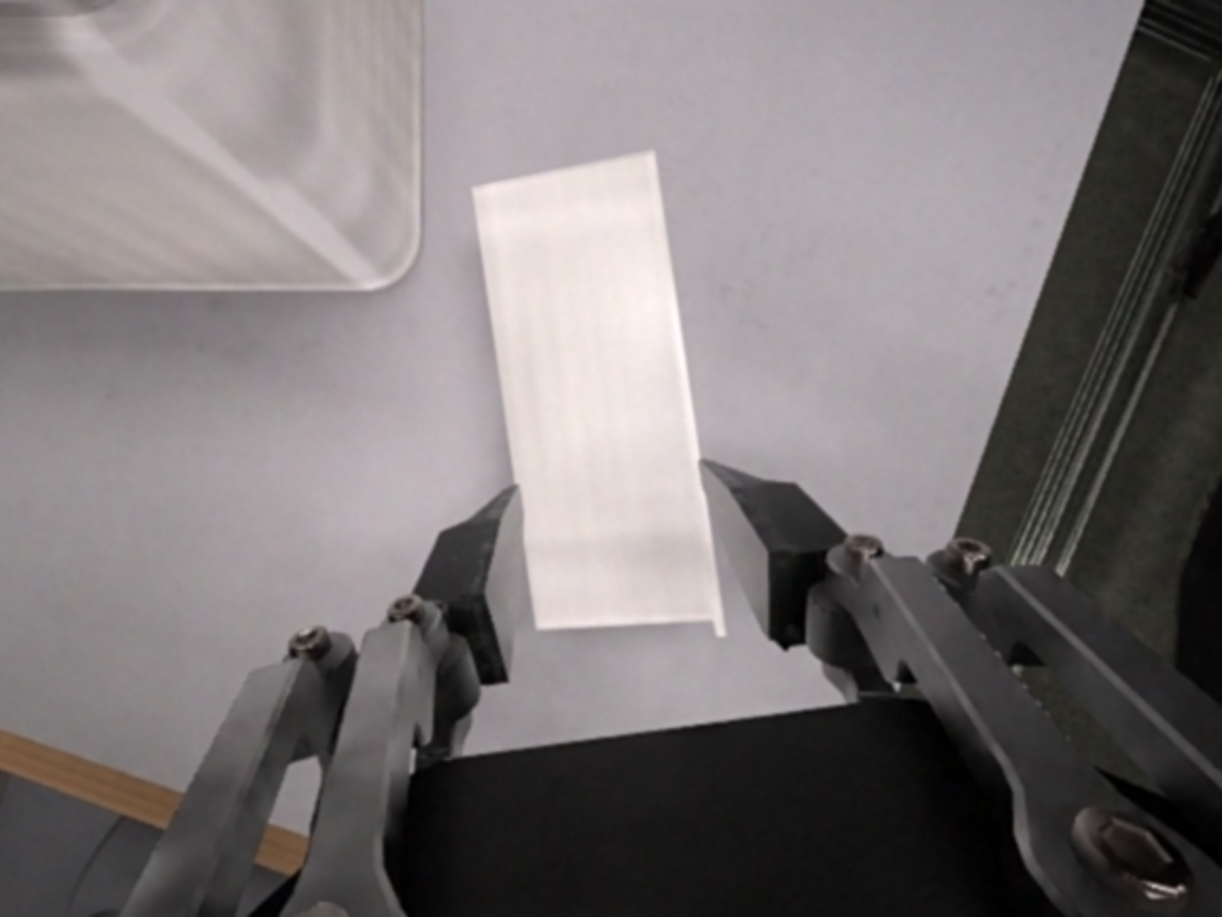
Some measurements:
Q1. Please, the length of the plastic divider? No need to be exact.
A1. Approximately 13 cm.

Q2. Tell me the width of the plastic divider in the real world. No need to be exact.
A2. Around 5 cm, I'd say.

Q3. Looking at this photo, what's the depth of the plastic divider? No need to be exact.
A3. I'd estimate 14 cm.

